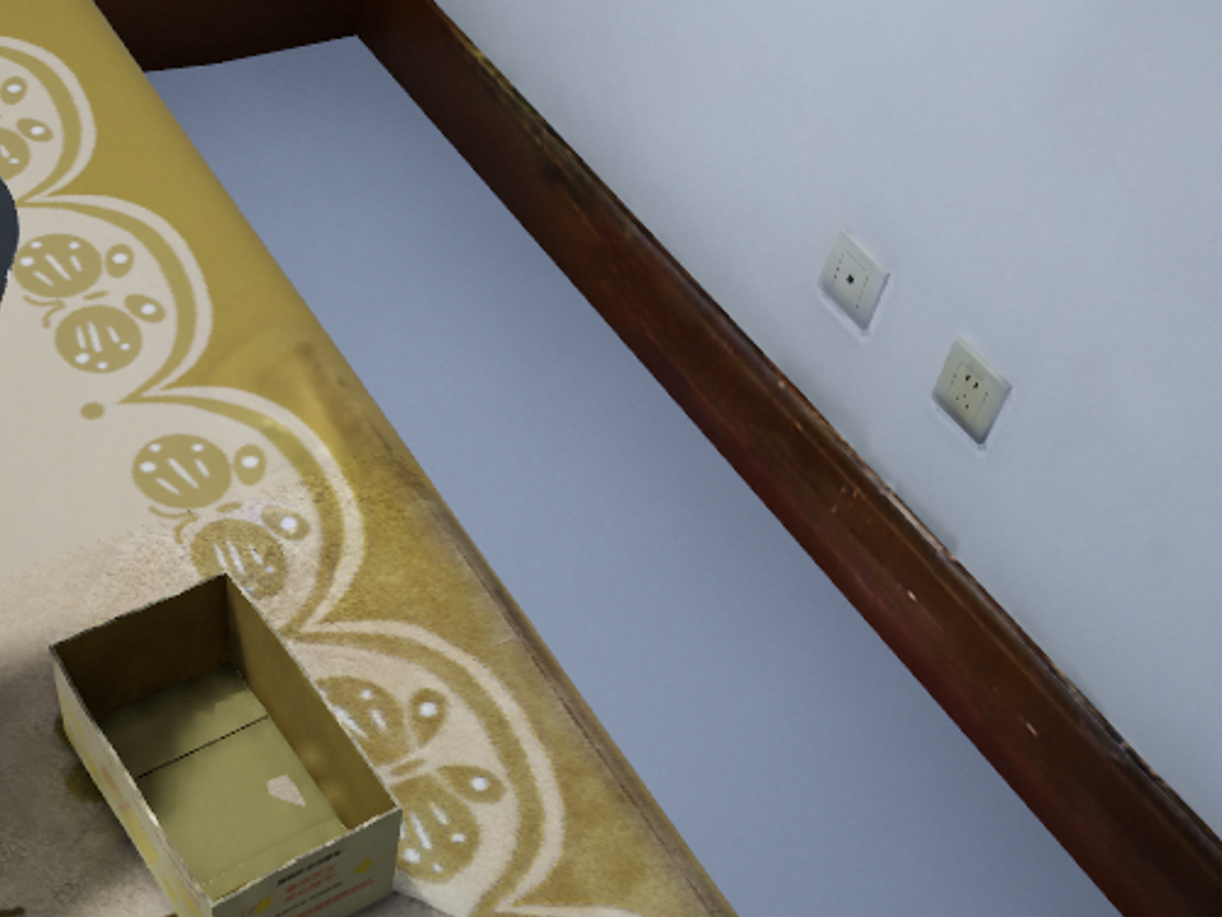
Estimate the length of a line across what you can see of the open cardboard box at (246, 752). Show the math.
True size: about 17.4 cm
Edges: (124, 828), (328, 702)
Size in pixels = sqrt((328 - 124)^2 + (828 - 702)^2) = 240 px
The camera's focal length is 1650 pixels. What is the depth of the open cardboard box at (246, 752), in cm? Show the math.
Distance from the camera = focal length * true size / size in pixels = 1650 * 17.4 / 240 = 119.6 cm
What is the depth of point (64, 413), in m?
1.46
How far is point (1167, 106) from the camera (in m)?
1.51
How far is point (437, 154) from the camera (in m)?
2.70
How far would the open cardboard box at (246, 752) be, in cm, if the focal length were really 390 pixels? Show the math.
Distance from the camera = focal length * true size / size in pixels = 390 * 17.4 / 240 = 28.3 cm
